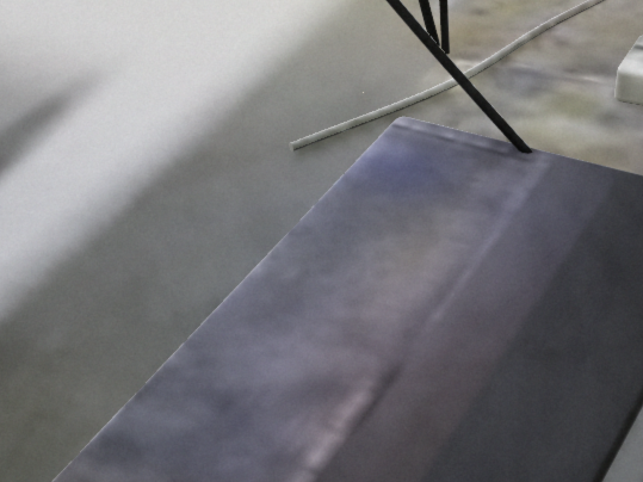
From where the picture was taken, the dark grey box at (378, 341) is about 59 centimetres away.
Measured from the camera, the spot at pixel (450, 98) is 91 centimetres away.
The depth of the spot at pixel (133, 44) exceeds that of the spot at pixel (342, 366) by 41 centimetres.
